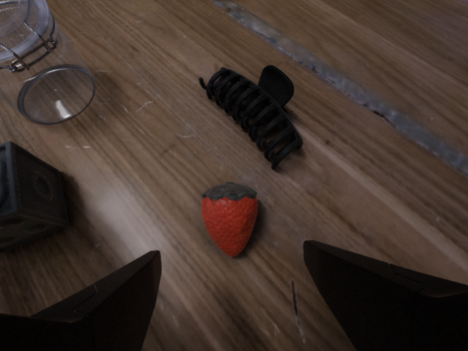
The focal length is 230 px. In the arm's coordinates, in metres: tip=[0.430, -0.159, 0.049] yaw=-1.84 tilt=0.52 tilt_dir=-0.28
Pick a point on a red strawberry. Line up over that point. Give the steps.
Red strawberry: at (229, 210)
Going straight down, the gripper lands at: (224, 260)
Gap right in the image ≈ 0.004 m
Gap up in the image ≈ 0.030 m
Image right, in the arm's axes = (cos(yaw), sin(yaw)) = (cos(-1.84), sin(-1.84)) = (-0.266, -0.964)
Image up, in the arm's axes = (-sin(yaw), cos(yaw)) = (0.964, -0.266)
Move = gap right × image right + gap up × image up = 0.004 × (-0.266, -0.964) + 0.030 × (0.964, -0.266) = (0.028, -0.012) m
Target = tip + move = (0.430, -0.159) + (0.028, -0.012) = (0.458, -0.171) m
Length of the move = √(0.028² + (-0.012)²) = 0.030 m
Lined up before the move (within 0.02 m)? 0.030 ≥ 0.02, so no
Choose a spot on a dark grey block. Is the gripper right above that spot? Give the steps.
Dark grey block: at (3, 215)
Going straight down, the gripper lands at: (224, 260)
Gap right in the image ≈ -0.133 m
Gap up in the image ≈ 0.033 m
Image right, in the arm's axes = (cos(yaw), sin(yaw)) = (cos(-1.84), sin(-1.84)) = (-0.266, -0.964)
Image up, in the arm's axes = (-sin(yaw), cos(yaw)) = (0.964, -0.266)
Move = gap right × image right + gap up × image up = -0.133 × (-0.266, -0.964) + 0.033 × (0.964, -0.266) = (0.067, 0.119) m
Target = tip + move = (0.430, -0.159) + (0.067, 0.119) = (0.497, -0.040) m
Length of the move = √(0.067² + 0.119²) = 0.137 m
Lined up (within 0.02 m)? 0.137 ≥ 0.02, so no
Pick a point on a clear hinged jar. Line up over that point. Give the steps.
Clear hinged jar: at (26, 62)
Going straight down, the gripper lands at: (224, 260)
Gap right in the image ≈ -0.137 m
Gap up in the image ≈ 0.143 m
Image right, in the arm's axes = (cos(yaw), sin(yaw)) = (cos(-1.84), sin(-1.84)) = (-0.266, -0.964)
Image up, in the arm's axes = (-sin(yaw), cos(yaw)) = (0.964, -0.266)
Move = gap right × image right + gap up × image up = -0.137 × (-0.266, -0.964) + 0.143 × (0.964, -0.266) = (0.174, 0.094) m
Target = tip + move = (0.430, -0.159) + (0.174, 0.094) = (0.604, -0.065) m
Length of the move = √(0.174² + 0.094²) = 0.198 m
Lined up before the move (within 0.02 m)? 0.198 ≥ 0.02, so no
